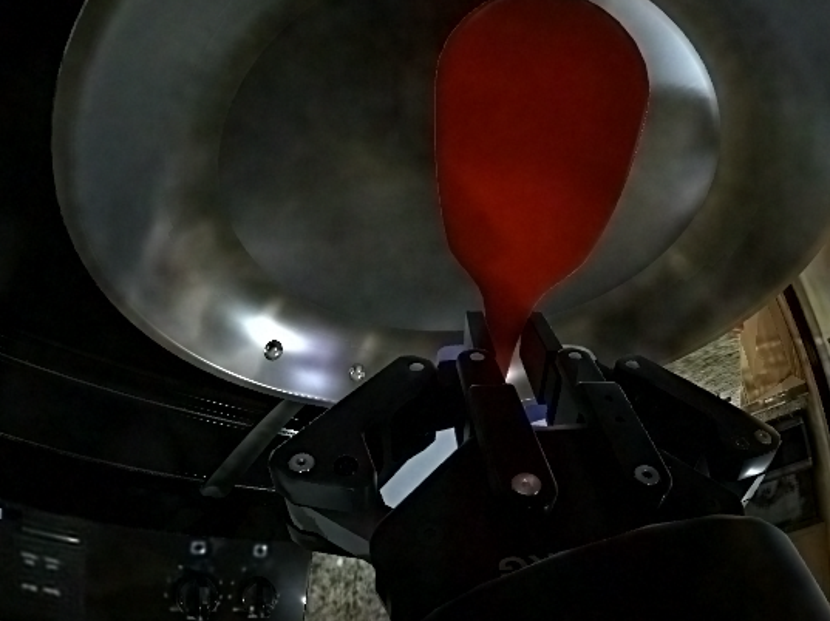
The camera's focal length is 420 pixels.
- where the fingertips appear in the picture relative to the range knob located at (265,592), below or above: Above.
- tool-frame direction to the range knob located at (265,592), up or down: Down.
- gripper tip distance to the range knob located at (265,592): 15.2 inches.
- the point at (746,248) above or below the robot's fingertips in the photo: Above.
